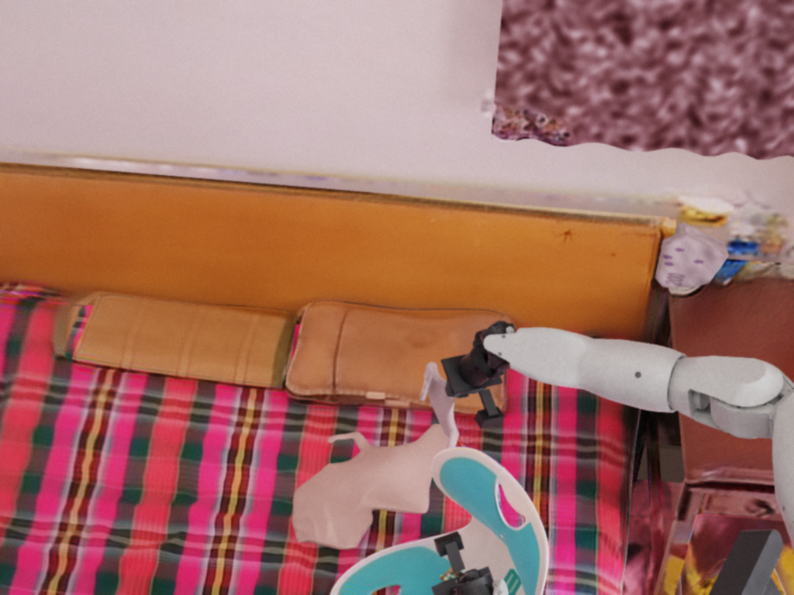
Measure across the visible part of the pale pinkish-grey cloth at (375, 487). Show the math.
Actual span ~ 26.1 cm
Endpoints: (293, 496), (430, 482)
Span in pixels = sqrt((430 - 293)**2 + (496 - 482)**2) = 138 px
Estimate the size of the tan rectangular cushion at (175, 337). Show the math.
Actual span ~ 43.0 cm
Endpoints: (84, 326), (292, 352)
Span in pixels = sqrt((292 - 84)**2 + (352 - 326)**2) = 210 px
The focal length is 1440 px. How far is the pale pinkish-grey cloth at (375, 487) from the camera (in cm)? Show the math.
Distance = focal length * actual span / span in pixels = 1440 * 26.1 / 138 = 272.3 cm
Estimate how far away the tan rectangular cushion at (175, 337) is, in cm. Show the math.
Distance = focal length * actual span / span in pixels = 1440 * 43.0 / 210 = 294.9 cm
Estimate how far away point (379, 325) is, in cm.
292.5
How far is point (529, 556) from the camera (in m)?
2.332
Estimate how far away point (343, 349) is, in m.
2.888
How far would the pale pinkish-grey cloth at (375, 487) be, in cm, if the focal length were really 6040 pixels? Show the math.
Distance = focal length * actual span / span in pixels = 6040 * 26.1 / 138 = 1142.3 cm
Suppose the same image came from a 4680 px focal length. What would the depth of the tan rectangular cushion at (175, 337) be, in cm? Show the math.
Distance = focal length * actual span / span in pixels = 4680 * 43.0 / 210 = 958.3 cm
